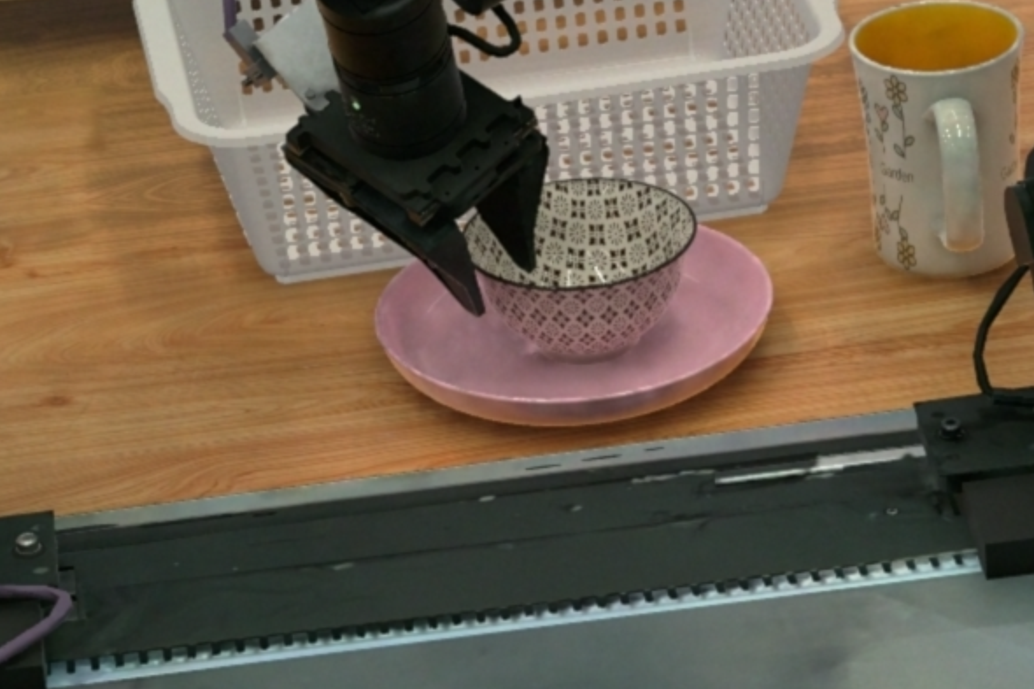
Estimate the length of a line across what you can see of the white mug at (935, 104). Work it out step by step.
Real size ~ 14.3 cm
Edge pixels: (935, 0), (935, 278)
Size in pixels = 278 - 0 = 278 px
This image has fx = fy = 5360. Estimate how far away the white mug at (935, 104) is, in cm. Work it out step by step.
Distance from the camera = focal length * real size / size in pixels = 5360 * 14.3 / 278 = 275.7 cm
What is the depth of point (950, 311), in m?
2.69
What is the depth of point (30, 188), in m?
2.90
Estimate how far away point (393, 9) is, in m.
2.48
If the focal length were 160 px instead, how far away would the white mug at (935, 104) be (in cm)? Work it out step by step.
Distance from the camera = focal length * real size / size in pixels = 160 * 14.3 / 278 = 8.2 cm
